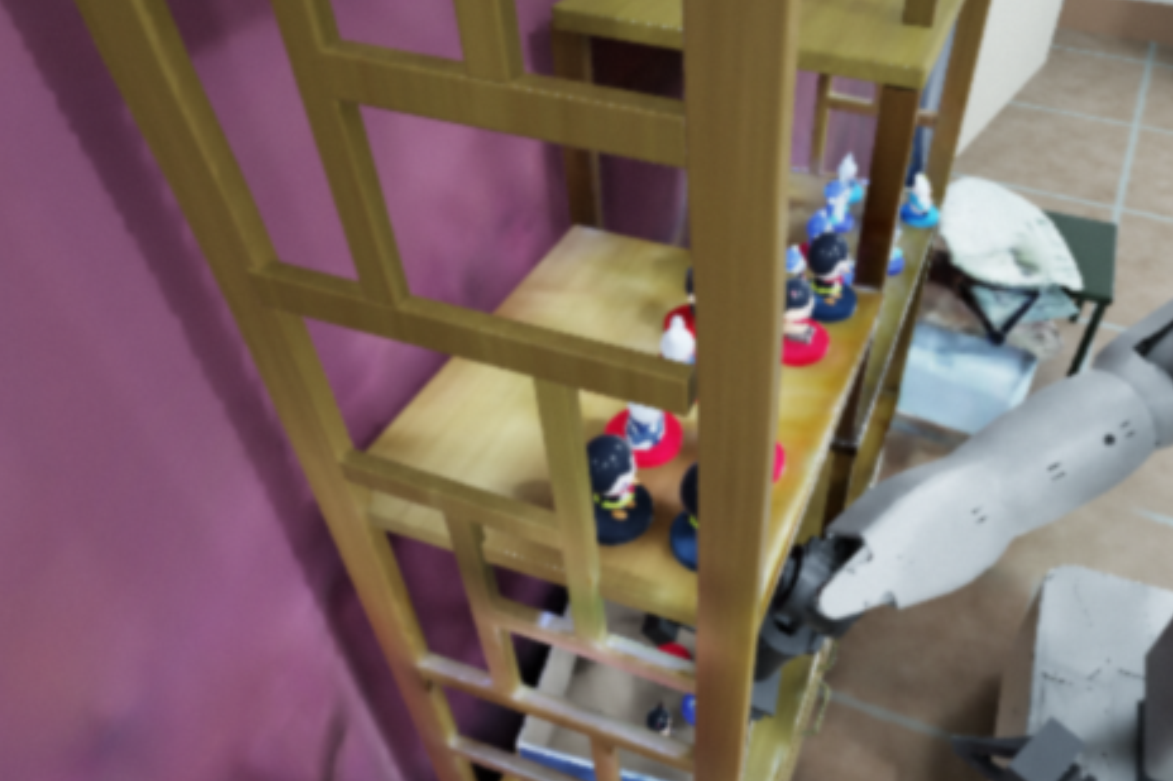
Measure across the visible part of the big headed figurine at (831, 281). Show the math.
Physical size ≈ 6.2 cm
Edge pixels: (831, 230), (831, 322)
Apparent size = 322 − 230 = 92 px
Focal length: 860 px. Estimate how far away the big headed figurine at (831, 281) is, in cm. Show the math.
Distance = focal length × physical size ÷ apparent size = 860 × 6.2 ÷ 92 = 58.0 cm
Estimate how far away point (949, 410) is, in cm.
170.9
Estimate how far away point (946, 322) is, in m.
1.712
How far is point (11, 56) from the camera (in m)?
0.308
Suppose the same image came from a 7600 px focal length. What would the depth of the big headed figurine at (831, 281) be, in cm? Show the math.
Distance = focal length × physical size ÷ apparent size = 7600 × 6.2 ÷ 92 = 512.2 cm
